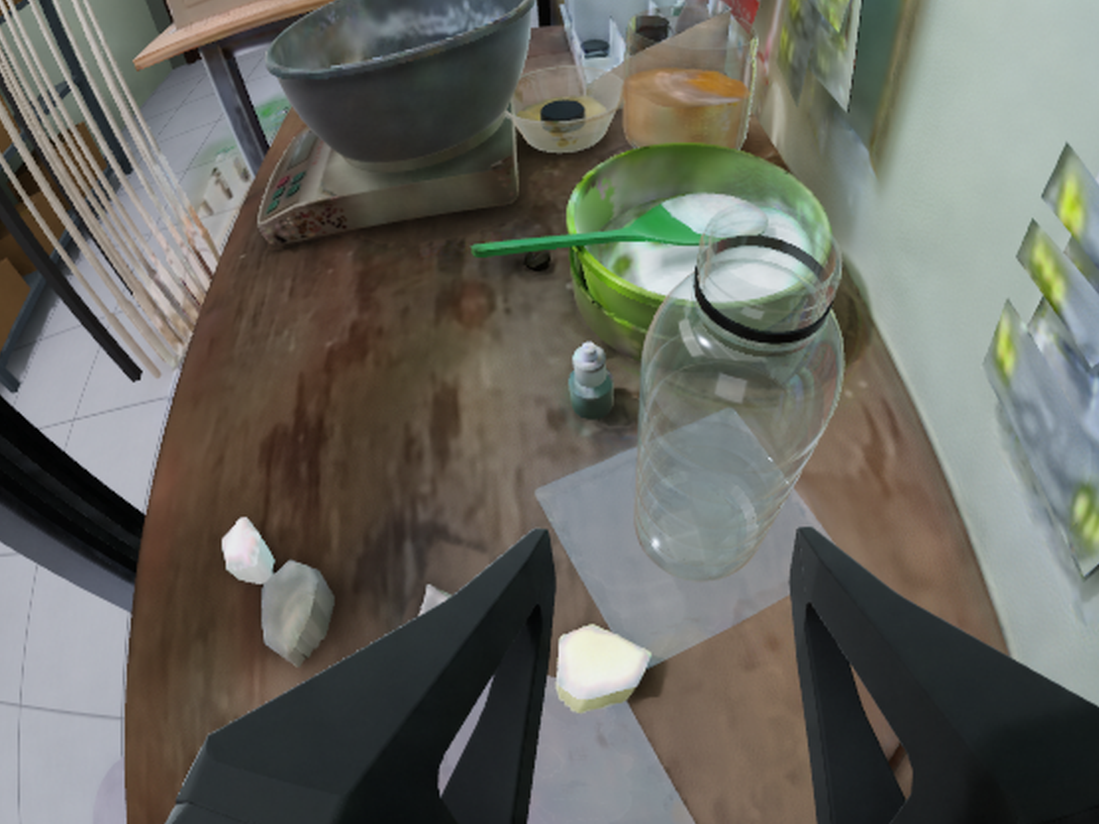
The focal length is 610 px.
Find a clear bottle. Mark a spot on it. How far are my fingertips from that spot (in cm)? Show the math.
Where the fingertips would meet: at (672, 554), depth ≈ 11.4 cm
Clear bottle: at (707, 371), depth ≈ 16.1 cm
Forward = object depth − fingertip depth = 16.1 − 11.4 = 4.7 cm
Right of the fingertips ≈ 1.2 cm
Down from the fingertips ≈ -4.0 cm
Distance = √(forward² + right² + down²) = √(4.7² + 1.2² + (-4.0)²) = 6.3 cm
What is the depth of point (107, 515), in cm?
53.4
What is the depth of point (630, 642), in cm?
26.6
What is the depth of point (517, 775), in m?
0.086
